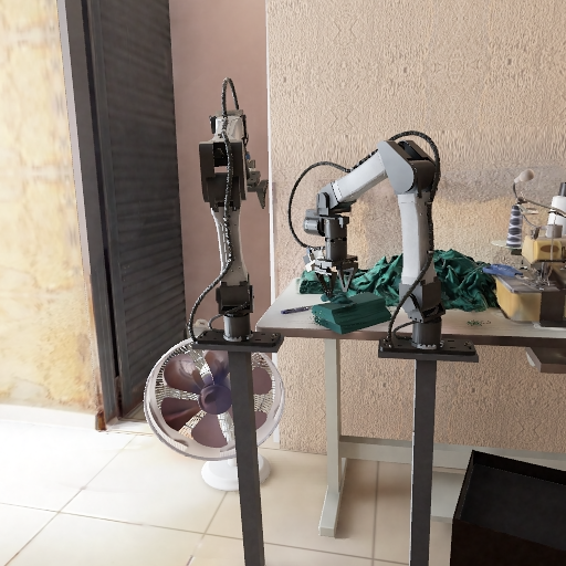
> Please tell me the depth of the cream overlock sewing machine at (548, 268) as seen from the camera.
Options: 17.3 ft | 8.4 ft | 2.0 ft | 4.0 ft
4.0 ft
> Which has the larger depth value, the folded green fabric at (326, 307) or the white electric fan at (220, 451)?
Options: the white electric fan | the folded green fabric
the white electric fan
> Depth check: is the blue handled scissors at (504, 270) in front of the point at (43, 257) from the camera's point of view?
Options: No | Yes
Yes
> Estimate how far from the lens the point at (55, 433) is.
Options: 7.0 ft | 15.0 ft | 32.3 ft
7.0 ft
